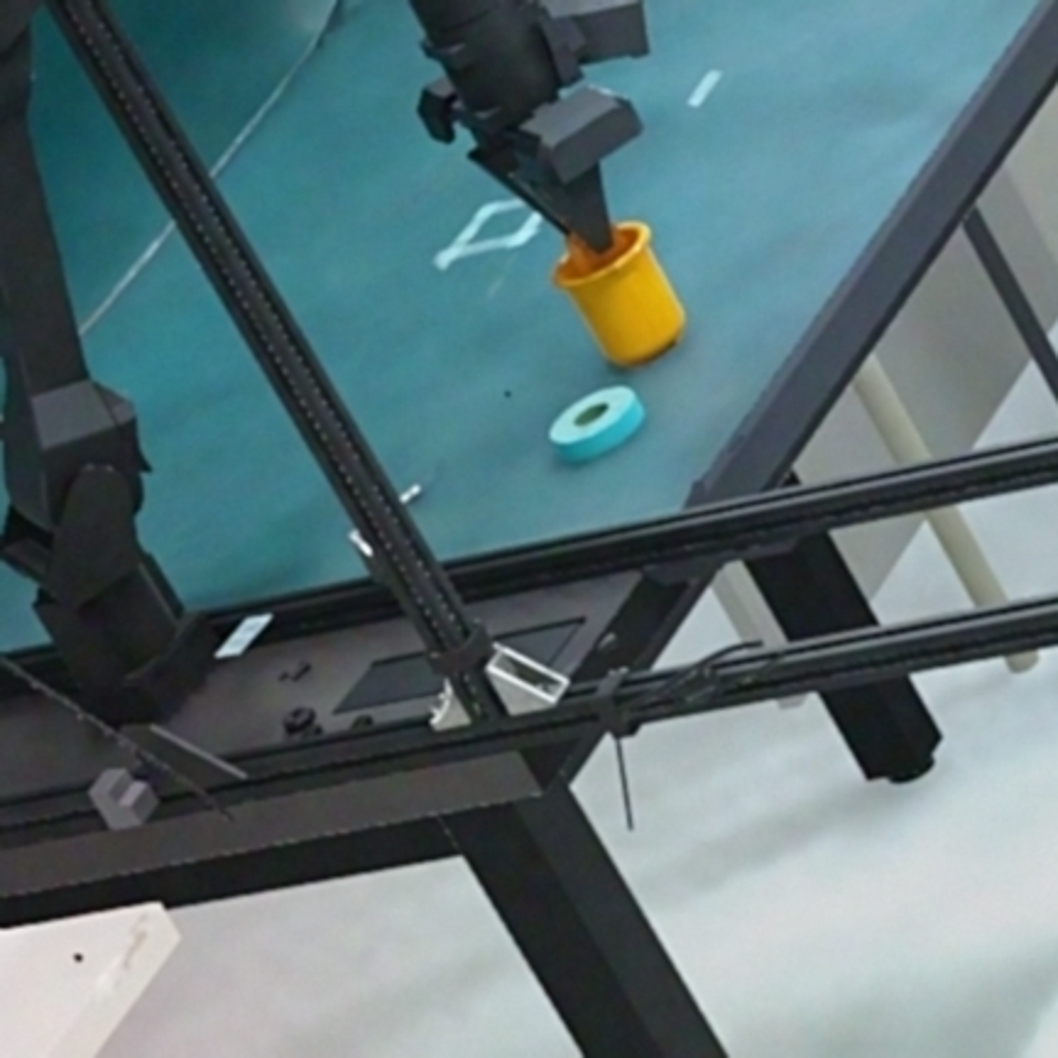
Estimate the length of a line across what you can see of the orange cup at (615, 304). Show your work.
True size ≈ 4.9 cm
Opposite edges: (585, 322), (663, 277)
Size in pixels = √((663 − 585)² + (322 − 277)²) = 90 px
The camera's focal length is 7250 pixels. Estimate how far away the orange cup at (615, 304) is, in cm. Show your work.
Depth = focal length × true size ÷ size in pixels = 7250 × 4.9 ÷ 90 = 394.7 cm
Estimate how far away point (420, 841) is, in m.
3.797
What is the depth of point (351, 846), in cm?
382.0
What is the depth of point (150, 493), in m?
4.175
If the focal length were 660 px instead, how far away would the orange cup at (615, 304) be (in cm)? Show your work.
Depth = focal length × true size ÷ size in pixels = 660 × 4.9 ÷ 90 = 35.9 cm
